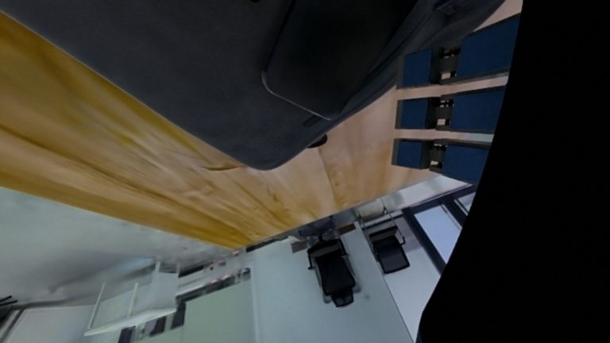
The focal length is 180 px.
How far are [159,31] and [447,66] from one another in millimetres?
191

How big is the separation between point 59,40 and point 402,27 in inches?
9.60

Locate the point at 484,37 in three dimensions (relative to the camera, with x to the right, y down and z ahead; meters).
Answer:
(0.100, -0.075, 0.101)

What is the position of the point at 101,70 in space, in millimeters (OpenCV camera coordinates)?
(-156, -78, 138)

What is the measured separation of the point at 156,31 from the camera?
11.0cm

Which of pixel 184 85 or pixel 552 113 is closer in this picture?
pixel 552 113

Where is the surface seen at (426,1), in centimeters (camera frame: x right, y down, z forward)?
(9.5, -13.3, 14.0)

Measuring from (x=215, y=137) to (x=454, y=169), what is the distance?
8.48 inches

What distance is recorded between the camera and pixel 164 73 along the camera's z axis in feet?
0.436

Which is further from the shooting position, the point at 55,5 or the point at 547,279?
the point at 55,5

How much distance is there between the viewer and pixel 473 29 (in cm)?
19.9

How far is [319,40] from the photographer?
0.119m

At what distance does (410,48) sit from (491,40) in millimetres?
92

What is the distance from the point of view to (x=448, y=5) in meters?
0.163

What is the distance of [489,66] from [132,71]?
23.4cm

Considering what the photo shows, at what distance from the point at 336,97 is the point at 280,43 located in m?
0.059

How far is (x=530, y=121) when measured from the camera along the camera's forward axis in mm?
17

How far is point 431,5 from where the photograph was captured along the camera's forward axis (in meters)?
0.148

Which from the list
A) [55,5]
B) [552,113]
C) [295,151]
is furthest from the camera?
[295,151]

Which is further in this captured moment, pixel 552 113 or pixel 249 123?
pixel 249 123

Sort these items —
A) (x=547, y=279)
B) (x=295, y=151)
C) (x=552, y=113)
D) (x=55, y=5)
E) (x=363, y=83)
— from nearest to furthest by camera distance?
(x=552, y=113) → (x=547, y=279) → (x=55, y=5) → (x=363, y=83) → (x=295, y=151)

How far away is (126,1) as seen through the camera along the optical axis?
0.323 ft

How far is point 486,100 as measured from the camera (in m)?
0.104
